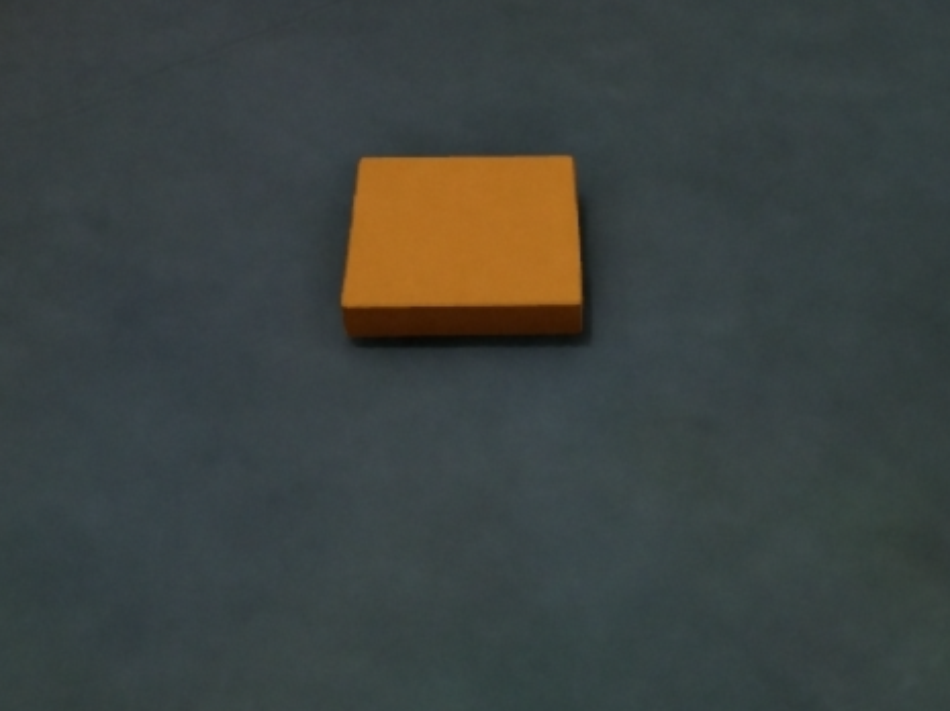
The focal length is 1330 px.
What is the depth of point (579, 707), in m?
0.117
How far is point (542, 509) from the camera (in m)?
0.132
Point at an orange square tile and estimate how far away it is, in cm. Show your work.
Position in the image: (413, 215)
Opposite edges: (347, 247), (580, 245)
Size in pixels = √((580 − 347)² + (247 − 245)²) = 233 px
Real size ≈ 2.6 cm
Distance from the camera = focal length × real size ÷ size in pixels = 1330 × 2.6 ÷ 233 = 14.8 cm
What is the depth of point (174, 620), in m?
0.122
